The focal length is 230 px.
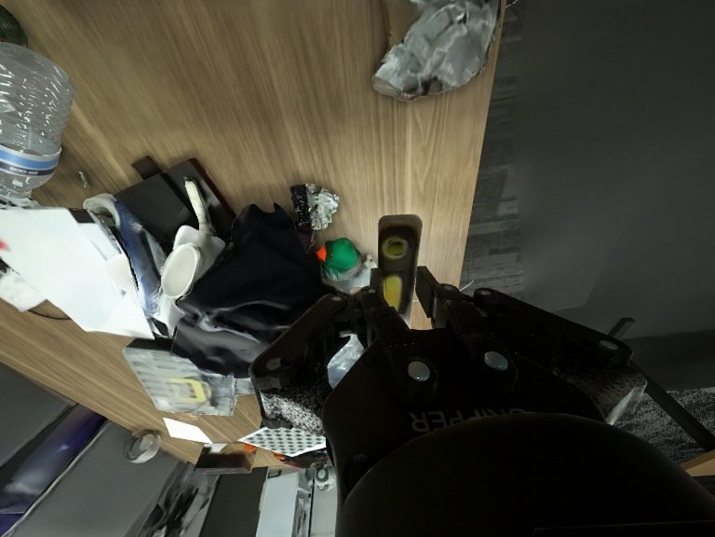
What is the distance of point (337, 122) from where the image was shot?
1.071 feet

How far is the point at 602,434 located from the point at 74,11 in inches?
20.41

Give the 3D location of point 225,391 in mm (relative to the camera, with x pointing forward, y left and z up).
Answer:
(587, 336, -312)

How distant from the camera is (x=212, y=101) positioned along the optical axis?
30.7 cm

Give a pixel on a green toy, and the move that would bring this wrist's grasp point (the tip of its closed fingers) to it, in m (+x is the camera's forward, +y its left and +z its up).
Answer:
(333, 252), offset (0.233, 0.070, 0.035)

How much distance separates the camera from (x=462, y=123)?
33.3 centimetres

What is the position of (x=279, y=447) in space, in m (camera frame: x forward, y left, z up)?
(0.729, 0.246, -0.564)

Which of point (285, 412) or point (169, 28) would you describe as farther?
point (169, 28)

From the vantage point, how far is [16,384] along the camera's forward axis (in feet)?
2.188

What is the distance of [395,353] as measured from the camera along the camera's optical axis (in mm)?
73

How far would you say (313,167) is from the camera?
360mm

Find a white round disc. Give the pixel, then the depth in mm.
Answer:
(178,271), 346 mm

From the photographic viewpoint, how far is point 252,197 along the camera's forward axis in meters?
0.384

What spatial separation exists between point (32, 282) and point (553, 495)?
76.3cm

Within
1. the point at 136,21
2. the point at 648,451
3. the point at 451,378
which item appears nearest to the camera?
the point at 648,451

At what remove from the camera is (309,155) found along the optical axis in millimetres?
350

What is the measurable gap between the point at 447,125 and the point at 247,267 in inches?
14.24

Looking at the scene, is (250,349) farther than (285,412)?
Yes

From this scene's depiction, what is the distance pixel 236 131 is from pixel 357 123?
0.174 m
